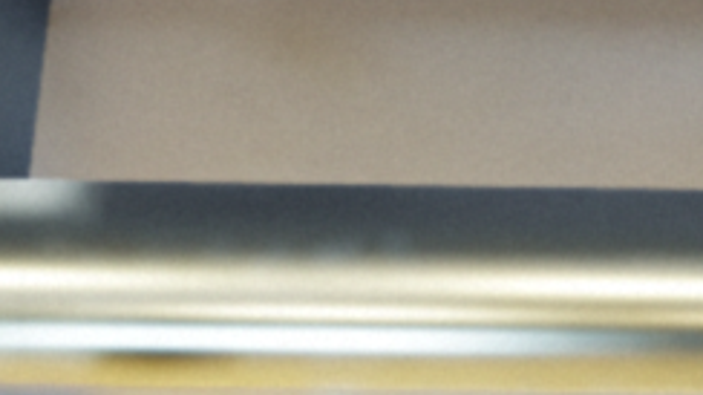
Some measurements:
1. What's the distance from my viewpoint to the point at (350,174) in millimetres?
That's 168mm.
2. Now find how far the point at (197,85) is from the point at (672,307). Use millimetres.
roughly 64mm
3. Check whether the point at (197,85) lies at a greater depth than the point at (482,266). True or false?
true
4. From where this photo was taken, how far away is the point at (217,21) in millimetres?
I'd say 130mm.
